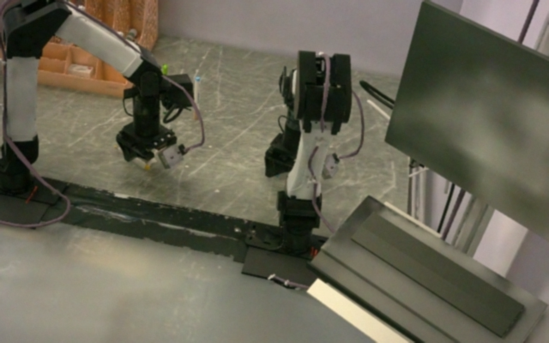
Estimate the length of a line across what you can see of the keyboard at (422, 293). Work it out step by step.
Physical size ≈ 13.6 cm
Edge pixels: (403, 326), (452, 246)
Apparent size = sqrt((452 - 403)^2 + (326 - 246)^2) = 94 px
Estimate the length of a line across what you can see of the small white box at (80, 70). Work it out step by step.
Physical size ≈ 6.2 cm
Edge pixels: (68, 68), (92, 72)
Apparent size = sqrt((92 - 68)^2 + (72 - 68)^2) = 24 px
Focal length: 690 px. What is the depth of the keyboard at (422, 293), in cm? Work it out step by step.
Distance = focal length * physical size / apparent size = 690 * 13.6 / 94 = 99.8 cm
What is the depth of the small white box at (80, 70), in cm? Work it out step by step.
Distance = focal length * physical size / apparent size = 690 * 6.2 / 24 = 178.2 cm
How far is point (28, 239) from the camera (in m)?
1.371
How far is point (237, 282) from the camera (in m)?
1.346
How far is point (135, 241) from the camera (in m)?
1.398
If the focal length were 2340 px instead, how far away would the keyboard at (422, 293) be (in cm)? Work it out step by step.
Distance = focal length * physical size / apparent size = 2340 * 13.6 / 94 = 338.6 cm
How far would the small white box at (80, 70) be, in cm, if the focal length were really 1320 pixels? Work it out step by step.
Distance = focal length * physical size / apparent size = 1320 * 6.2 / 24 = 341.0 cm
